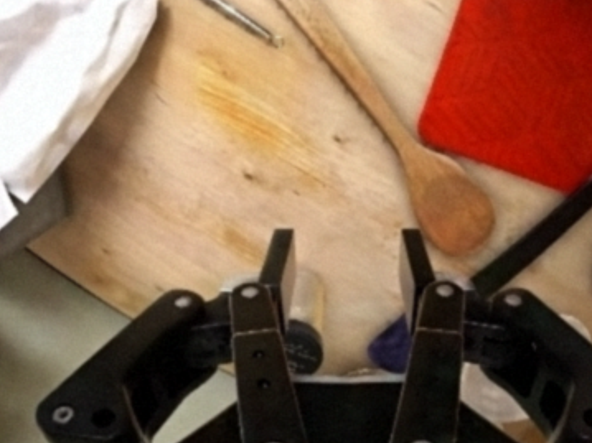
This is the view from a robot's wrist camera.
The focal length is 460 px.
From the lens, the white cloth near (4, 37) is about 25.8 centimetres away.
Measured in 3D, the distance from the white cloth near (4, 37) to the red trivet mat near (548, 124) is 44.5 centimetres.
In the real scene, the surface at (373, 254) and the wooden spoon near (446, 206) are separated by 8.0 centimetres, point to point.
Measured from the camera, the wooden spoon near (446, 206) is 38.8 centimetres away.
The photo places the surface at (551, 221) at a depth of 37.7 centimetres.
Checking the red trivet mat near (548, 124) against the surface at (169, 224), the farther from the camera turns out to be the surface at (169, 224).
